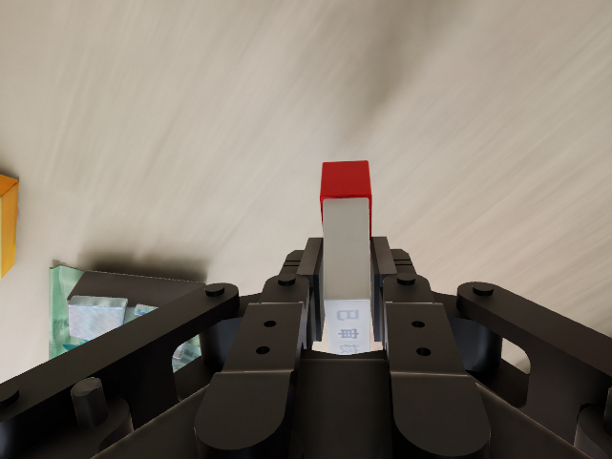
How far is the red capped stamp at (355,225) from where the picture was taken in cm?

13 centimetres

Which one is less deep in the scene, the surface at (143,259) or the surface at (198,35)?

The surface at (198,35)

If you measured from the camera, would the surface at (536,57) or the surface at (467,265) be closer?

The surface at (536,57)

